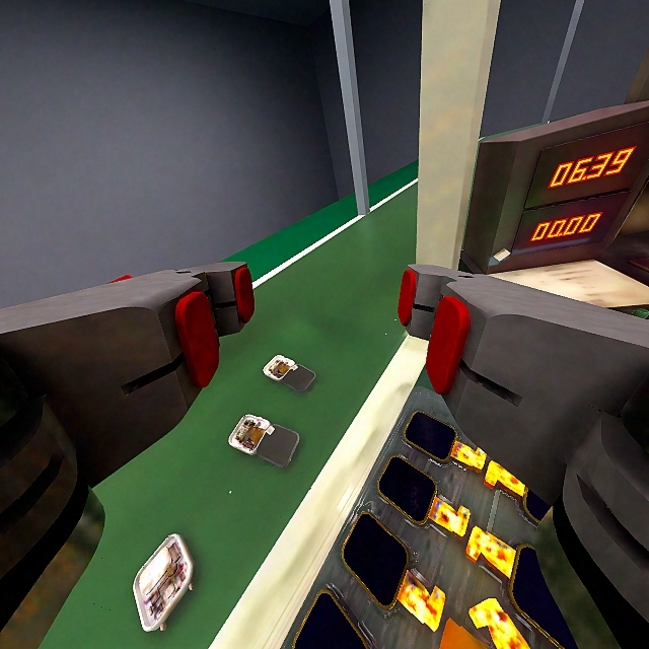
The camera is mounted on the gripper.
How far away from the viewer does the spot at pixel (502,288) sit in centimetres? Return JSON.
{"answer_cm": 6.6}
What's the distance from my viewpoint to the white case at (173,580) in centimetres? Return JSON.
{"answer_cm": 16.5}
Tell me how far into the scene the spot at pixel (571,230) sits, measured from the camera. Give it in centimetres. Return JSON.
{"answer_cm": 20.5}
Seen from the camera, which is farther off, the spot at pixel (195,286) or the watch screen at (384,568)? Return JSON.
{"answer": "watch screen at (384,568)"}
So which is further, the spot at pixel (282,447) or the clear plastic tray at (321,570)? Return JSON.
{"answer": "spot at pixel (282,447)"}
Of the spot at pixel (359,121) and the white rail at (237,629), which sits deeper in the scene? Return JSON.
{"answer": "spot at pixel (359,121)"}
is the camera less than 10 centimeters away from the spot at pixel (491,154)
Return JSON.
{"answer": false}
